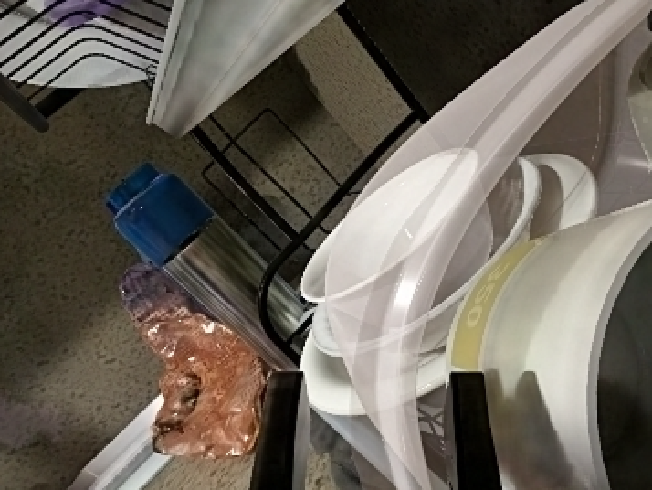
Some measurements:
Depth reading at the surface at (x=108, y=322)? About 0.860 m
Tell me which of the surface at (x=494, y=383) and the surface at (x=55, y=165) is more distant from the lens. The surface at (x=55, y=165)
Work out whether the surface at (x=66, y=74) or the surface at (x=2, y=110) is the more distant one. The surface at (x=2, y=110)
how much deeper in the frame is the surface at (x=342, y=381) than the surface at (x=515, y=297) About 0.187 m
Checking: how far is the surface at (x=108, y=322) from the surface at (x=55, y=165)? About 0.238 m
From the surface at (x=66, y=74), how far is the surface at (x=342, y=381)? About 0.257 m
